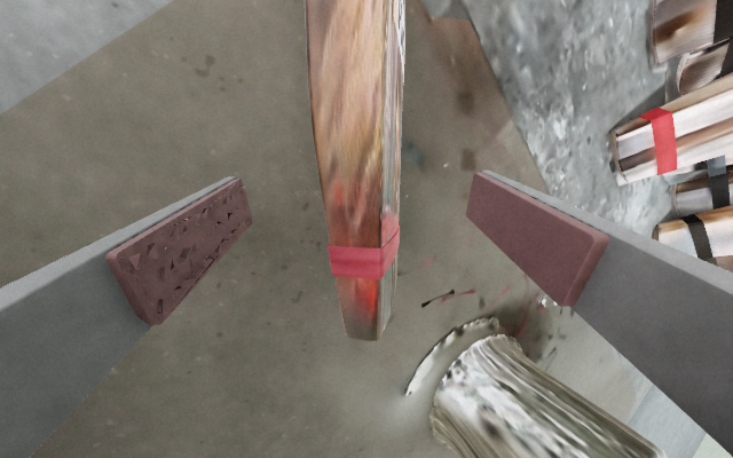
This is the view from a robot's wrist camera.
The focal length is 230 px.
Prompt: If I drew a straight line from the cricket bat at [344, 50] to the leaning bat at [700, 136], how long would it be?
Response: 55.4 centimeters

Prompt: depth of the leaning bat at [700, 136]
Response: 33.9 centimeters

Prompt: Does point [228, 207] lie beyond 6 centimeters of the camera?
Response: Yes

